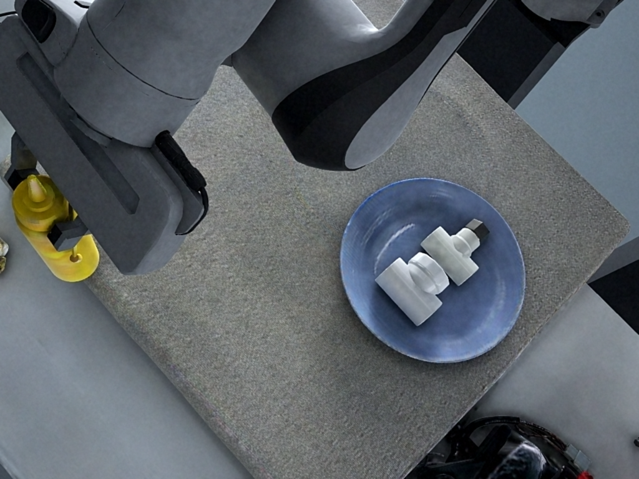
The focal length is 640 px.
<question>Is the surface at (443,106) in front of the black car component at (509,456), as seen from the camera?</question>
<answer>nope</answer>
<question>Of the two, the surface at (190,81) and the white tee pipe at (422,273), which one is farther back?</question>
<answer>the white tee pipe at (422,273)</answer>
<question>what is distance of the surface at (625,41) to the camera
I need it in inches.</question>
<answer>74.1 inches</answer>
